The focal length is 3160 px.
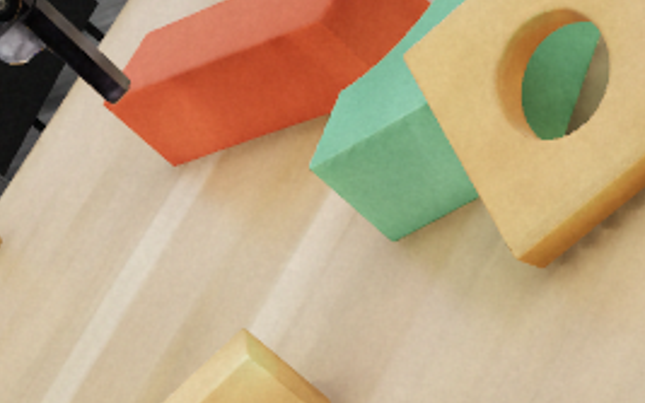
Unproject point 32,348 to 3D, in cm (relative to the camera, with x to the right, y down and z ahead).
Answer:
(-10.9, 5.6, 119.0)

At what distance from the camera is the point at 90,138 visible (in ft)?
4.289

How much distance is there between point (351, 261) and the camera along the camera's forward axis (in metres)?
1.014

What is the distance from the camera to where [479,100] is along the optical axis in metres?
0.911

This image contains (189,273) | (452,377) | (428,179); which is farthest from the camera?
(189,273)

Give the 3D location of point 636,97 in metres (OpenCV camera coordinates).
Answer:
(0.087, -0.029, 0.880)

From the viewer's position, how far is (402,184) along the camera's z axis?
976 millimetres

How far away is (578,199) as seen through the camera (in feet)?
2.902

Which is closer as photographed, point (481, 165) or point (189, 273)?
point (481, 165)

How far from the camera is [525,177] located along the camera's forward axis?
0.896m

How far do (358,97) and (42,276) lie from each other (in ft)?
0.924

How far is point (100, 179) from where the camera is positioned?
126.2 cm

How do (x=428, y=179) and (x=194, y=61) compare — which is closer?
(x=428, y=179)

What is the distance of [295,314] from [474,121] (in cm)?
13.5

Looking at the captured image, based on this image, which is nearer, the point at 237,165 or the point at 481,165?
the point at 481,165

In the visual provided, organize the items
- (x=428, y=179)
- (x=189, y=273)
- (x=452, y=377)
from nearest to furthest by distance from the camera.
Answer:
(x=452, y=377)
(x=428, y=179)
(x=189, y=273)

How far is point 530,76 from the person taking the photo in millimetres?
952

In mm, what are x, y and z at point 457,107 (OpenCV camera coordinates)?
(39, -27, 915)

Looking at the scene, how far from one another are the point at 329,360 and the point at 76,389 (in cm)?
17.6

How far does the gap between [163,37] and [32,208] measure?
148 mm

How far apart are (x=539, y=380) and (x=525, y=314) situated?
3.7 cm

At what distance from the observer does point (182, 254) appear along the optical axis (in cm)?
113.5

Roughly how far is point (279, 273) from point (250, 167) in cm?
9.6
